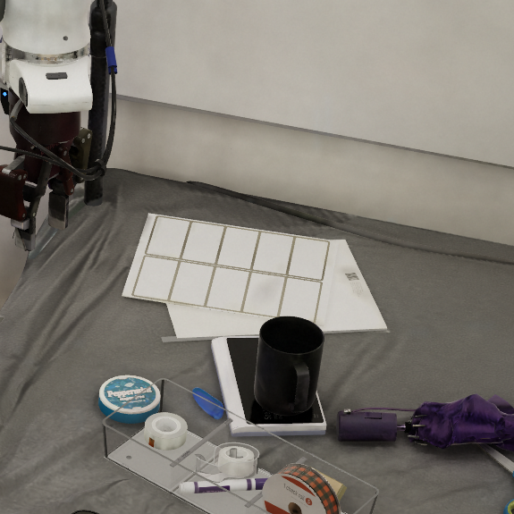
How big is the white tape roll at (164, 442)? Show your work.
Actual size ≈ 5.3 cm
Edge pixels: (145, 429), (186, 433)
Size in pixels = √((186 - 145)² + (433 - 429)²) = 41 px
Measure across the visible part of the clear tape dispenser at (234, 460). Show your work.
Actual size ≈ 7.8 cm
Edge pixels: (195, 466), (259, 457)
Size in pixels = √((259 - 195)² + (466 - 457)²) = 65 px
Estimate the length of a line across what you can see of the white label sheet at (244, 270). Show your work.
Actual size ≈ 27.8 cm
Edge pixels: (135, 254), (331, 284)
Size in pixels = √((331 - 135)² + (284 - 254)²) = 198 px
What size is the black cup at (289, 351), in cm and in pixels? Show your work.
Actual size ≈ 12.6 cm
Edge pixels: (283, 415), (293, 316)
Size in pixels = √((293 - 283)² + (415 - 316)²) = 100 px
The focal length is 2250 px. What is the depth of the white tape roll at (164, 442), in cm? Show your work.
Distance = focal length × actual size / size in pixels = 2250 × 5.3 / 41 = 290.9 cm
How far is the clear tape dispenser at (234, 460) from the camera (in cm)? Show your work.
Distance = focal length × actual size / size in pixels = 2250 × 7.8 / 65 = 270.0 cm
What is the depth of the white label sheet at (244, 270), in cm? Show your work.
Distance = focal length × actual size / size in pixels = 2250 × 27.8 / 198 = 315.9 cm
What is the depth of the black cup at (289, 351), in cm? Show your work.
Distance = focal length × actual size / size in pixels = 2250 × 12.6 / 100 = 283.5 cm
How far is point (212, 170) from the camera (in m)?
3.320
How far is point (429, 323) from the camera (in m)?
3.092
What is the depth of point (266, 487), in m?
2.673
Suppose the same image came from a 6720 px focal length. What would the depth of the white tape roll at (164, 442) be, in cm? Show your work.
Distance = focal length × actual size / size in pixels = 6720 × 5.3 / 41 = 868.7 cm
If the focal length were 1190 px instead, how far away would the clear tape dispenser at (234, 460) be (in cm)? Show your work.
Distance = focal length × actual size / size in pixels = 1190 × 7.8 / 65 = 142.8 cm
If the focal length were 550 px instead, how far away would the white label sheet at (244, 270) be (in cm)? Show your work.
Distance = focal length × actual size / size in pixels = 550 × 27.8 / 198 = 77.2 cm
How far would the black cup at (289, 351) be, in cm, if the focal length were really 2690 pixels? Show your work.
Distance = focal length × actual size / size in pixels = 2690 × 12.6 / 100 = 338.9 cm
